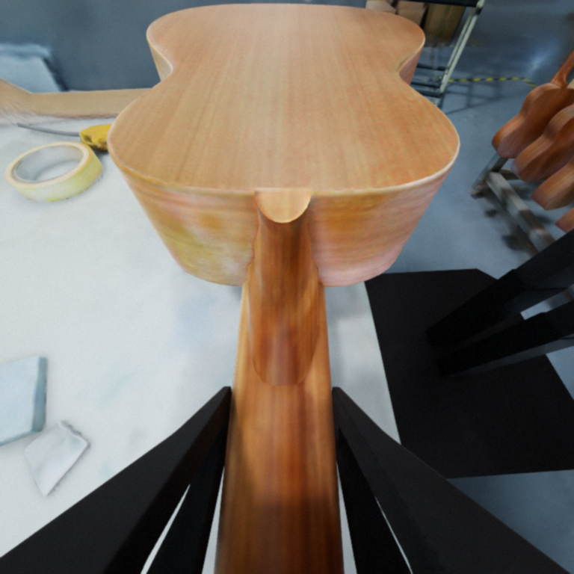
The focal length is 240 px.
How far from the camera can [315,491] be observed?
74 millimetres

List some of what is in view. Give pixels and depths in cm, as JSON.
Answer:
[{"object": "yellow masking tape roll", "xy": [36, 190], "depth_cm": 27.2}, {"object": "brown wooden ukulele", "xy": [275, 150], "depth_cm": 9.2}, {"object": "yellow air blow gun", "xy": [99, 132], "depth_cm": 33.3}]

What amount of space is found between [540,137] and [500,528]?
4.899 ft

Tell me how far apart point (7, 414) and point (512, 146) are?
5.641 feet

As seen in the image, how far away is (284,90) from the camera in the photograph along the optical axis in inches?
4.71

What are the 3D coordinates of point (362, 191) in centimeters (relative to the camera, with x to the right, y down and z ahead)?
(2.6, -3.3, 8.1)

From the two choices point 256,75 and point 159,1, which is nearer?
point 256,75

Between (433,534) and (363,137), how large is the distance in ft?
0.39

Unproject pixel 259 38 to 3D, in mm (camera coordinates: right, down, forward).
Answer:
(-19, -169, 161)

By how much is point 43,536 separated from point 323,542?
0.07 meters

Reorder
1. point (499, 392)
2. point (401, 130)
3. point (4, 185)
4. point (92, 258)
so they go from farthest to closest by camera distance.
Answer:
point (499, 392)
point (4, 185)
point (92, 258)
point (401, 130)

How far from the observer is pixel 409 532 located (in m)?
0.04

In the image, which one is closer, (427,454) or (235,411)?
(235,411)

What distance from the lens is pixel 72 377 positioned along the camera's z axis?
18.3 cm

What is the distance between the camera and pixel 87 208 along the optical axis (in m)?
0.28

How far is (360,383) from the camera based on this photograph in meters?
0.18

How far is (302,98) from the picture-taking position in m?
0.12

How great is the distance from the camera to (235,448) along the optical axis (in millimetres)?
82
